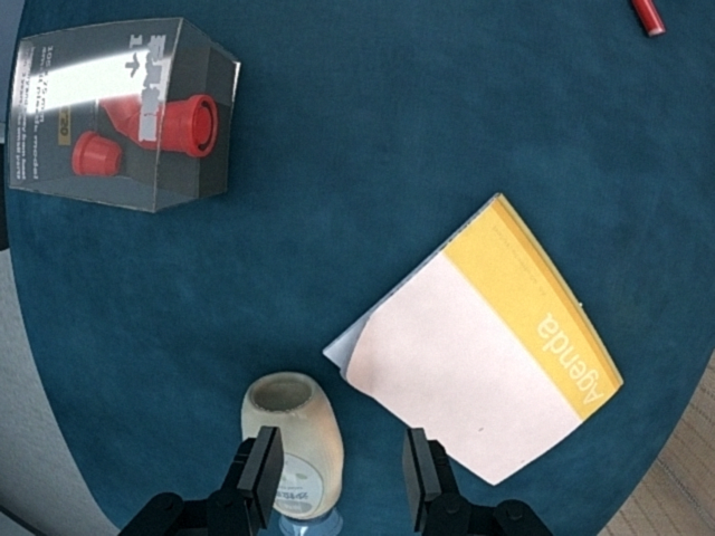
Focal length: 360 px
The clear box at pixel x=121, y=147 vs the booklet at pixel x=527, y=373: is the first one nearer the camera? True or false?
true
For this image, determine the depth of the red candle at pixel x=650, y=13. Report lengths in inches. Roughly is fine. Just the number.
5
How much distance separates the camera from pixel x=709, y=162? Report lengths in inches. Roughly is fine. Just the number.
7
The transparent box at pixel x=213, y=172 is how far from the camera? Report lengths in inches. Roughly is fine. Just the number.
7
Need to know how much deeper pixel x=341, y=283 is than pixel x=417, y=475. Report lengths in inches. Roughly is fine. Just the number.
4
